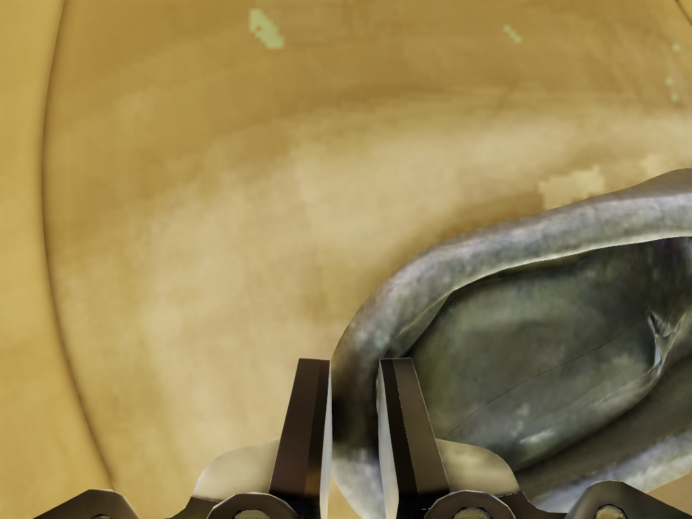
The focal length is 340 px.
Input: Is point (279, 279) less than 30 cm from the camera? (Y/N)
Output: Y
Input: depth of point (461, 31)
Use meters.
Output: 0.154 m
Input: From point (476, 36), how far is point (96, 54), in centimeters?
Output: 22.6 cm
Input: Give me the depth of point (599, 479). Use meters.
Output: 0.056 m
